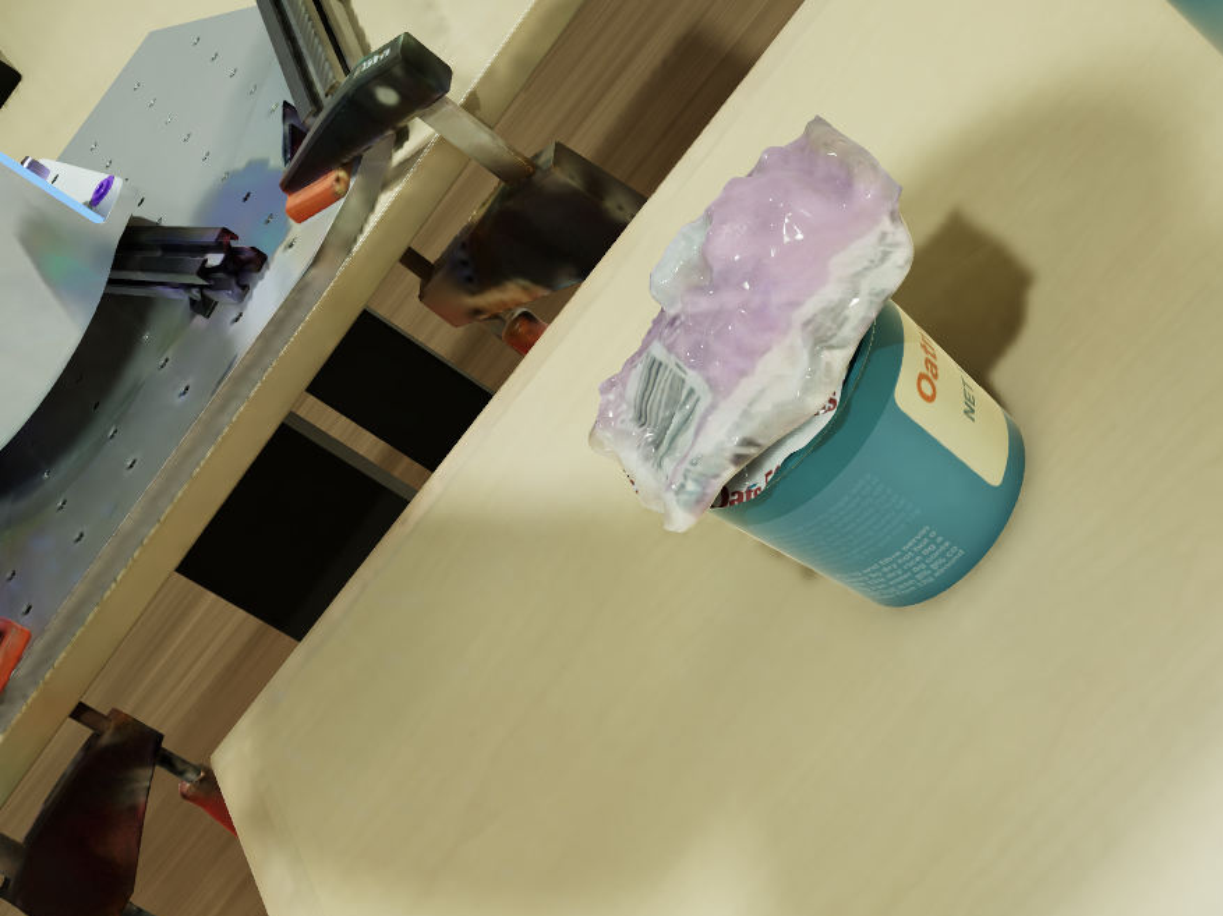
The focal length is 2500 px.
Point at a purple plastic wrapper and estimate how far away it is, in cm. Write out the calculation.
Pixel: (742, 297)
Opposite edges: (608, 457), (893, 179)
Size in pixels = sqrt((893 - 608)^2 + (457 - 179)^2) = 398 px
Real size: about 11.7 cm
Depth = focal length * real size / size in pixels = 2500 * 11.7 / 398 = 73.5 cm
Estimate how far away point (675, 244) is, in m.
0.705
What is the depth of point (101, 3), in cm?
153.5
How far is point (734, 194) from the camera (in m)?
0.700
